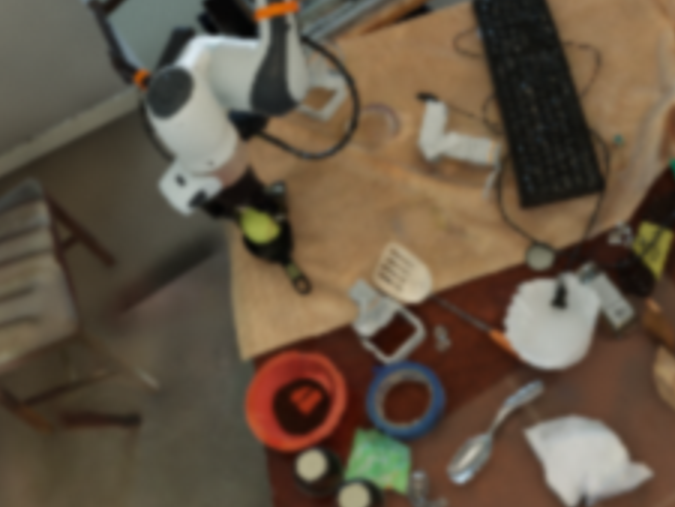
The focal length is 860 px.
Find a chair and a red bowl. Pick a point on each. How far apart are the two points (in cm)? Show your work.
Chair: at (37, 316), depth ≈ 192.0 cm
Red bowl: at (304, 412), depth ≈ 122.8 cm
Gap across the image ≈ 60.6 cm
Depth gap = 192.0 − 122.8 = 69.2 cm
Total distance = √(gap across the image² + depth gap²) = √(60.6² + 69.2²) = 92.0 cm
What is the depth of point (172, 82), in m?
1.058
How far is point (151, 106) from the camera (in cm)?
106.1
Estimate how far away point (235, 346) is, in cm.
225.6
